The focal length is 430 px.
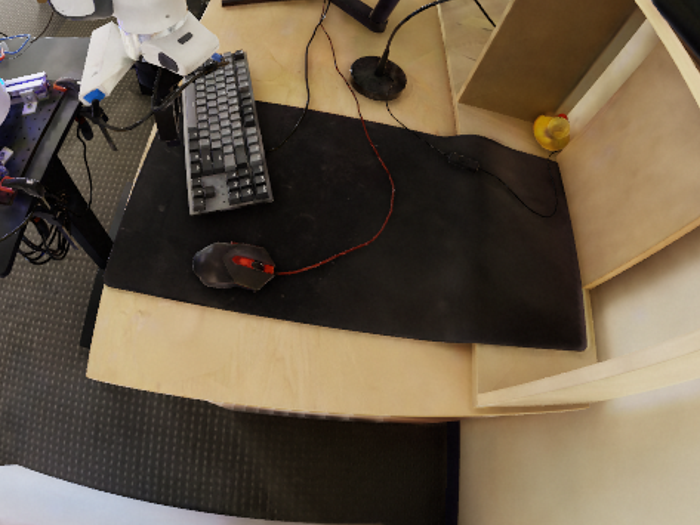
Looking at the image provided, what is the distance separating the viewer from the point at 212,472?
45.10 inches

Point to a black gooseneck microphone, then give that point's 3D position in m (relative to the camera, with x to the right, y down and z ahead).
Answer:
(366, 85), at (0.032, -0.350, 0.787)

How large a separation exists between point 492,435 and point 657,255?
0.68m

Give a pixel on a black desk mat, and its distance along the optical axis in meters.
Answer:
(515, 272), 0.686 meters

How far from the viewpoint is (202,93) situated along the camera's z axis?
0.70 meters

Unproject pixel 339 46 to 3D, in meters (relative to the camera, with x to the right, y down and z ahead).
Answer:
(-0.023, -0.475, 0.852)

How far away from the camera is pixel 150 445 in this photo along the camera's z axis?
113.5 cm

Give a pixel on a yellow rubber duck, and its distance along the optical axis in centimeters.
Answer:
[558, 139], 79.4 centimeters

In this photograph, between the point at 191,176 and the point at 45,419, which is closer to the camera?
the point at 191,176

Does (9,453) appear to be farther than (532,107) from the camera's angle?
Yes

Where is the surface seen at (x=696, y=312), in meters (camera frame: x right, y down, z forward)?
(0.519, 0.082, 0.487)

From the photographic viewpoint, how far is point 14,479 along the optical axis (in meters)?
0.81

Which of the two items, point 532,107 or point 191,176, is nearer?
point 191,176

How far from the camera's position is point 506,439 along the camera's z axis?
0.97m

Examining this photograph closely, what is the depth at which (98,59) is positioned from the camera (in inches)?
16.77

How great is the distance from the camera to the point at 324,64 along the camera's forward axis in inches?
32.33

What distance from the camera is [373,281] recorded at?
651 mm

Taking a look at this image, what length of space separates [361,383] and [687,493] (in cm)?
53.9

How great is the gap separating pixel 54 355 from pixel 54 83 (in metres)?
0.91

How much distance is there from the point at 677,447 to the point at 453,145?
0.67m
